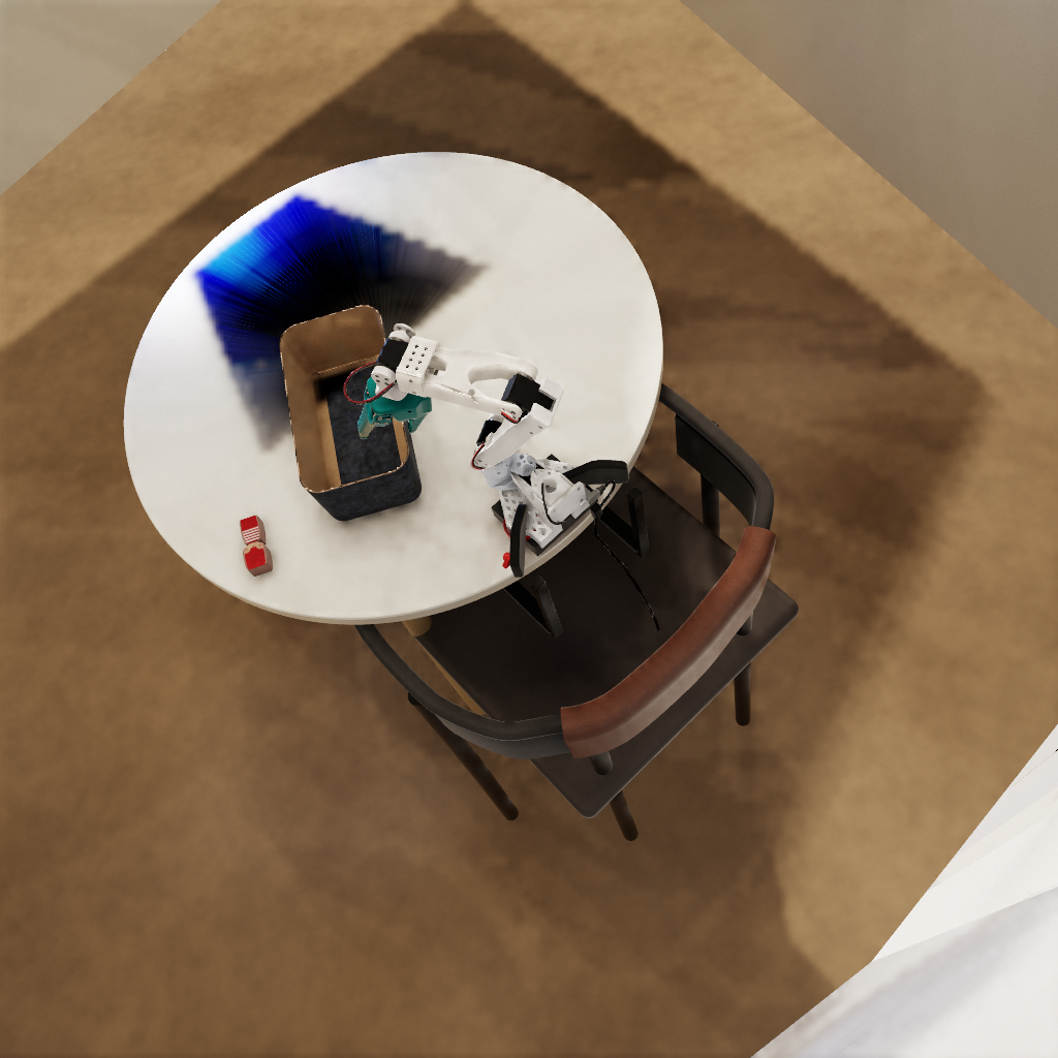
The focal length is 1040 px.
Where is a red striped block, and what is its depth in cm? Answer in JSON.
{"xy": [254, 530], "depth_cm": 127.6}
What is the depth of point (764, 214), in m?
2.31
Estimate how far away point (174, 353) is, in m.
1.44
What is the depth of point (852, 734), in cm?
179.9
